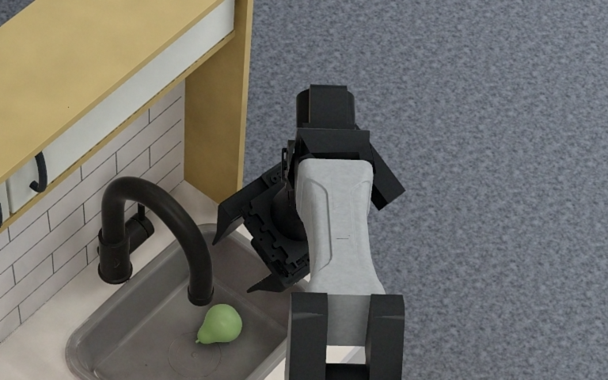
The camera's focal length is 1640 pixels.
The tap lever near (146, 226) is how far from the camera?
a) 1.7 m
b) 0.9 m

a) 1.7 m

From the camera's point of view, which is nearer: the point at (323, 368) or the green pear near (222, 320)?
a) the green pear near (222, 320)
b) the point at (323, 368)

b) the point at (323, 368)

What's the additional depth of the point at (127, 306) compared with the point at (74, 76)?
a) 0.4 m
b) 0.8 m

a) 0.4 m

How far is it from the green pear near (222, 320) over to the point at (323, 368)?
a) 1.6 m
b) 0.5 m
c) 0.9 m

b) 0.5 m

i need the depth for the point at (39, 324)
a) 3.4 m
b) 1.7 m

b) 1.7 m

